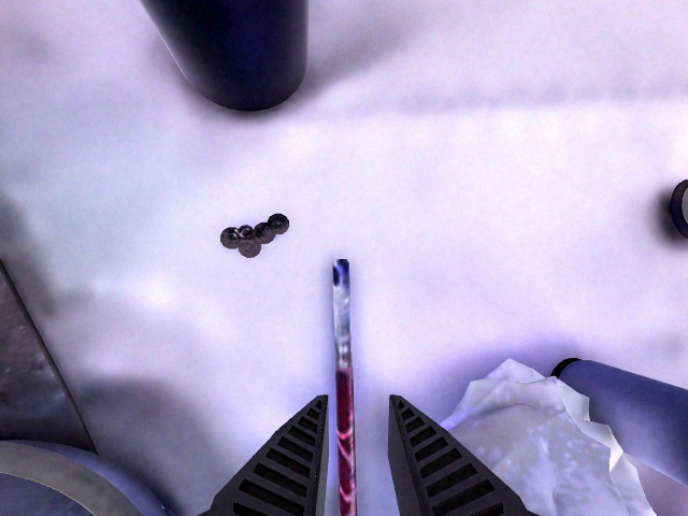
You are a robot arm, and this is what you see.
The camera is separated from the pen near (340, 292) by 12.0 centimeters.
The surface at (11, 498) is at a depth of 9.8 centimeters.
Along the camera's viewing axis, the surface at (231, 485) is 6.6 centimeters out.
Between the surface at (231, 109) and the pen near (340, 292), the distance is 10.1 centimeters.
The surface at (17, 505) sits 9.8 centimeters from the camera.
